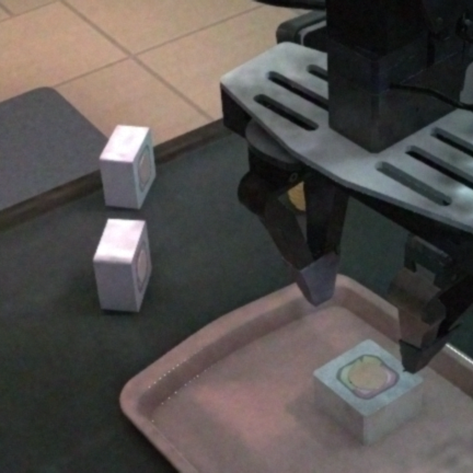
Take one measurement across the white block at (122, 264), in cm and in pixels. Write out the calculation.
Actual size ≈ 5.0 cm
Edges: (122, 220), (122, 310)
Apparent size = 310 - 220 = 90 px
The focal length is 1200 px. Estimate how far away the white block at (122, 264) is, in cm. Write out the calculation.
Distance from the camera = focal length · actual size / apparent size = 1200 · 5.0 / 90 = 66.7 cm
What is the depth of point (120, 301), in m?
0.66
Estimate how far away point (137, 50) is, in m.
2.38
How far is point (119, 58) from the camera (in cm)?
237.1
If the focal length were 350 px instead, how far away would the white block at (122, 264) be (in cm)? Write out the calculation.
Distance from the camera = focal length · actual size / apparent size = 350 · 5.0 / 90 = 19.4 cm
